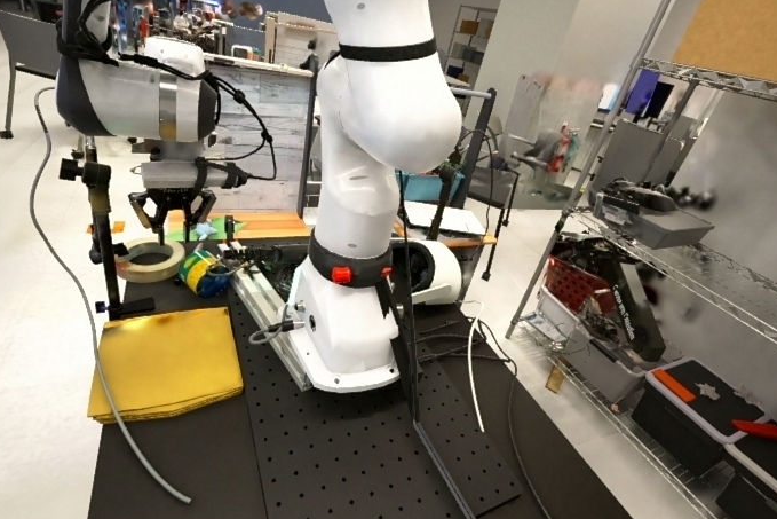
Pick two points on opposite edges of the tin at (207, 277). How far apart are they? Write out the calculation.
Actual size ≈ 8.6 cm
Opposite edges: (186, 256), (221, 292)
Size in the image = √((221 - 186)² + (292 - 256)²) = 50 px
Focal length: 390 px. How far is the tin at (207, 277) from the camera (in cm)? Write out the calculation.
Distance = focal length × actual size / size in the image = 390 × 8.6 / 50 = 67.1 cm
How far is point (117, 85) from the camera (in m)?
0.480
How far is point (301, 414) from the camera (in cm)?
52.1
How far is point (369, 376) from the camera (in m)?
0.520
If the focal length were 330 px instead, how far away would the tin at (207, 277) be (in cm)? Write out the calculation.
Distance = focal length × actual size / size in the image = 330 × 8.6 / 50 = 56.8 cm
